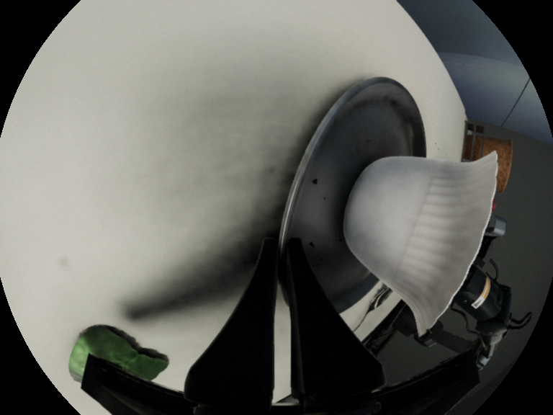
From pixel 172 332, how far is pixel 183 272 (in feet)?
0.152

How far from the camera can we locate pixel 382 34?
0.319ft

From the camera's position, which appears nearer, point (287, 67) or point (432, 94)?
point (287, 67)

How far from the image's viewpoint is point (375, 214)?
98mm

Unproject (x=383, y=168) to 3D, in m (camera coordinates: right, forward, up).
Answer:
(0.064, 0.105, 0.023)

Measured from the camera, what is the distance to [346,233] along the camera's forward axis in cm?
12.4

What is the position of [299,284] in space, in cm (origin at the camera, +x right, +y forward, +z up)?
(0.9, 6.7, -2.8)

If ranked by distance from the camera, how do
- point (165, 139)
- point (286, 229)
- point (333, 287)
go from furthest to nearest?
point (333, 287) > point (286, 229) > point (165, 139)

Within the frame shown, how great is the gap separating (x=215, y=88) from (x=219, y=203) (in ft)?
0.153

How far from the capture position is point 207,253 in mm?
85

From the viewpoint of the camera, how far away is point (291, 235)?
10.9cm

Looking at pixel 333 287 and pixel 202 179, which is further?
pixel 333 287

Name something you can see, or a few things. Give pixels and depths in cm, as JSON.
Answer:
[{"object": "white pot", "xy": [410, 233], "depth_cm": 7.7}]

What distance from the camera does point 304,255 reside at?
80mm

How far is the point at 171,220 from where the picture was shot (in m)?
0.071

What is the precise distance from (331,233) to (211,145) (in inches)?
3.79

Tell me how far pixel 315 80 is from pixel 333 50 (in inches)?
1.06

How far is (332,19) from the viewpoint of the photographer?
0.242 ft
